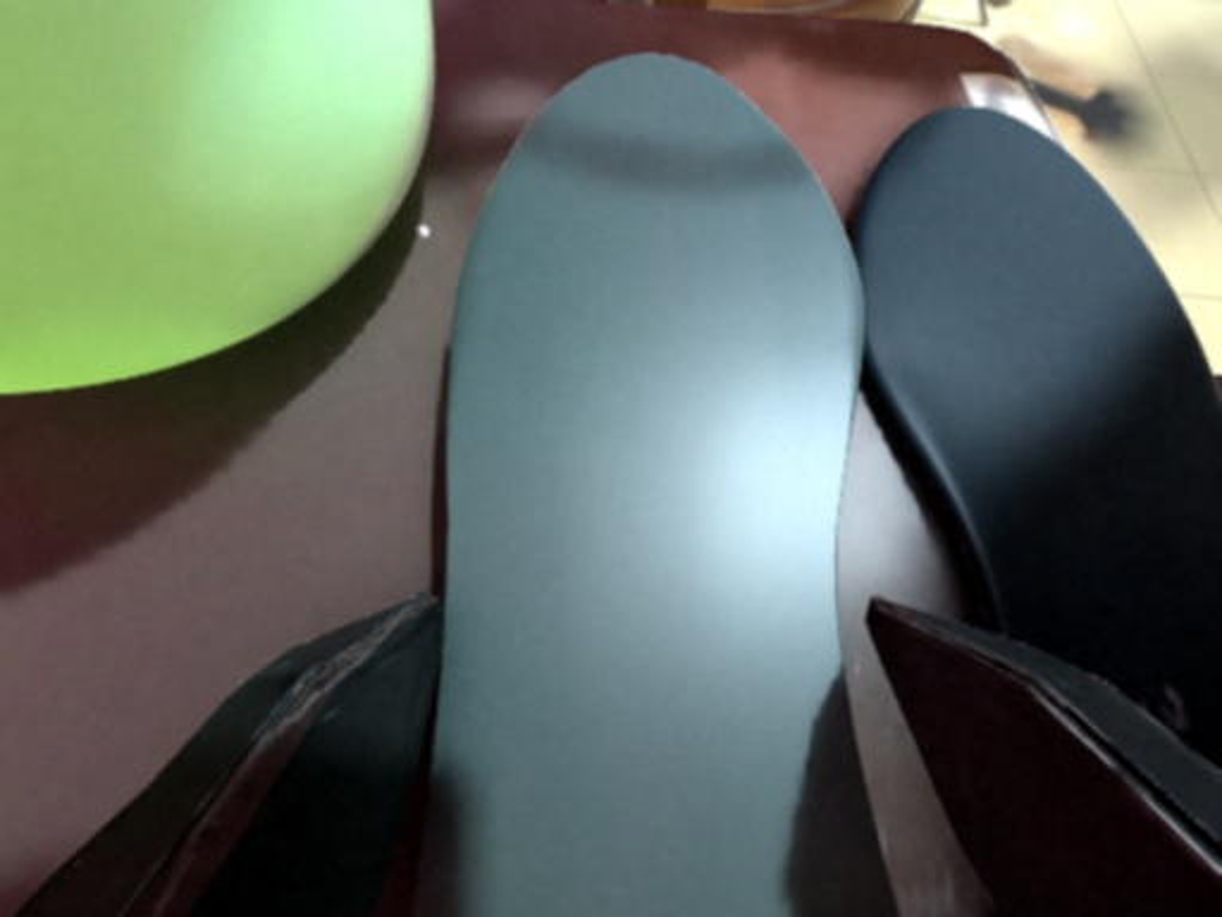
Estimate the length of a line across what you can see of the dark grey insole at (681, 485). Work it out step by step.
True size ≈ 7.3 cm
Opposite edges: (446, 485), (842, 485)
Size in pixels = 842 - 446 = 396 px
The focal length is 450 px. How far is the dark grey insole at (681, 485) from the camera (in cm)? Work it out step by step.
Depth = focal length · true size / size in pixels = 450 · 7.3 / 396 = 8.3 cm
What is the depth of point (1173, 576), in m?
0.097
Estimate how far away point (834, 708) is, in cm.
7.1
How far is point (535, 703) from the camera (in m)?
0.071
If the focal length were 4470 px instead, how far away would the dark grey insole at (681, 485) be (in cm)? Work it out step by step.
Depth = focal length · true size / size in pixels = 4470 · 7.3 / 396 = 82.4 cm
